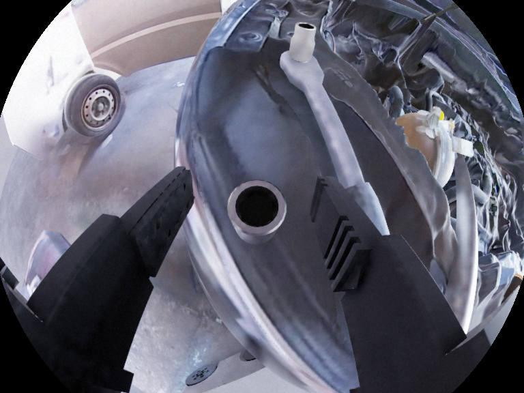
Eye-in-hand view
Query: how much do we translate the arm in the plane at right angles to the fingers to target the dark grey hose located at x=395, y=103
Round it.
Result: About 23 cm right and 5 cm up.
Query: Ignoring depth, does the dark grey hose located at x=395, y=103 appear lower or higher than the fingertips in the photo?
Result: The dark grey hose located at x=395, y=103 is higher in the photo.
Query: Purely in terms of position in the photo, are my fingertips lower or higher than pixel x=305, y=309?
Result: In the photo, the fingertips appear higher than pixel x=305, y=309.
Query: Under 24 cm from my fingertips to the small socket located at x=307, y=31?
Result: Yes
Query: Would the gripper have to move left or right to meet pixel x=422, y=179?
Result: Confirmed: right.
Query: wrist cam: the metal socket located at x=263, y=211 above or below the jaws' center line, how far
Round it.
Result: 2 cm down relative to the gripper axis.
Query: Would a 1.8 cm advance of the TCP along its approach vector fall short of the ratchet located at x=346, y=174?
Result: Yes
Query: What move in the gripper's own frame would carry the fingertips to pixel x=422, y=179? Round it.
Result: Move 15 cm right, 2 cm down and 6 cm forward.
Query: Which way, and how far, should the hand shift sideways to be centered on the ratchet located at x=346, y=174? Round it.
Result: From here, 5 cm right.
